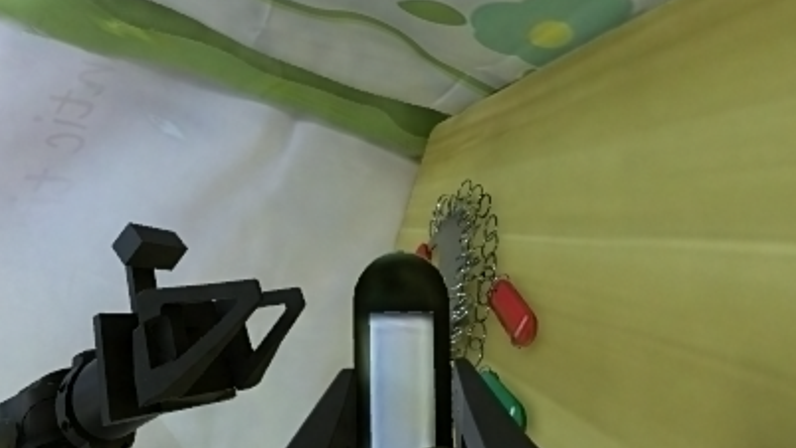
Prompt: How far do the fingertips need to slide left or right to match up with the grey keyring rack located at (458, 232)?
Response: 0.052 m right, more or less.

Prompt: If the gripper moves 0.16 m in the direction it points, is it still short of the grey keyring rack located at (458, 232), or not? Reply YES or NO.
Response: YES

